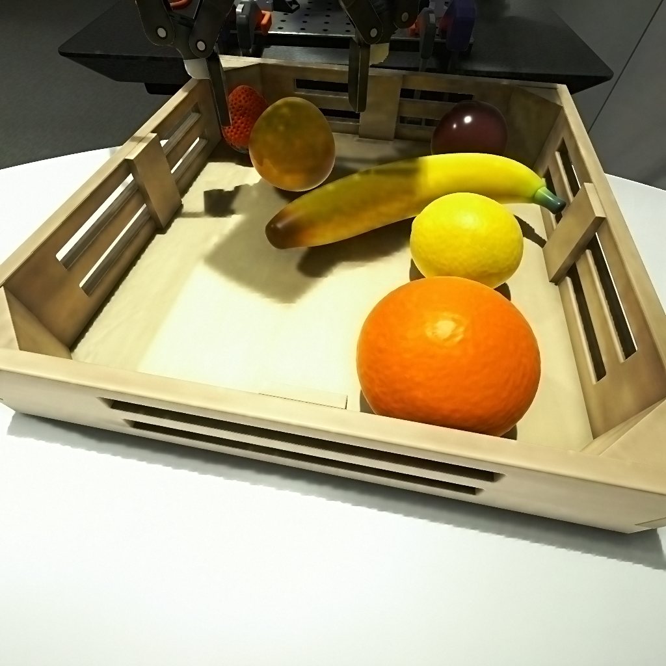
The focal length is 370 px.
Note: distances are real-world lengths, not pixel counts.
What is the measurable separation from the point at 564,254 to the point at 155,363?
0.235m

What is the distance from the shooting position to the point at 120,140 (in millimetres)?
1763

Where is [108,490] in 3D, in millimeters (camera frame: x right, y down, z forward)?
(-96, 68, 158)

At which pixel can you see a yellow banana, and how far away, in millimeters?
(378, 193), 224 millimeters

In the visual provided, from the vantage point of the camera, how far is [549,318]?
0.210 metres

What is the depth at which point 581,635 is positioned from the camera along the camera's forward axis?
132 mm

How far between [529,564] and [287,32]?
51.3 centimetres

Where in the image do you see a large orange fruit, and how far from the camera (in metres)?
(461, 365), 0.119 metres

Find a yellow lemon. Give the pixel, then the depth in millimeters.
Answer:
(494, 255), 180 millimeters

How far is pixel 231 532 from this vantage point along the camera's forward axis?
0.149 m

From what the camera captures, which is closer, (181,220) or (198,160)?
(181,220)

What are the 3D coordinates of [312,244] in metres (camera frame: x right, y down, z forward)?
(-0.012, -0.054, 0.222)

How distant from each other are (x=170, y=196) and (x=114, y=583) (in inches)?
8.75

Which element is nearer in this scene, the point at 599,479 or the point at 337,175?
the point at 599,479

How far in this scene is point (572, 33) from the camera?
1.520 ft

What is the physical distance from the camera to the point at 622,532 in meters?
0.150

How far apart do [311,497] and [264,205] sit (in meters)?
0.201

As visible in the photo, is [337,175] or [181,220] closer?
[181,220]

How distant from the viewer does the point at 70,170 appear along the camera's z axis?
0.980 feet

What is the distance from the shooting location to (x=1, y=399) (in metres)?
0.163
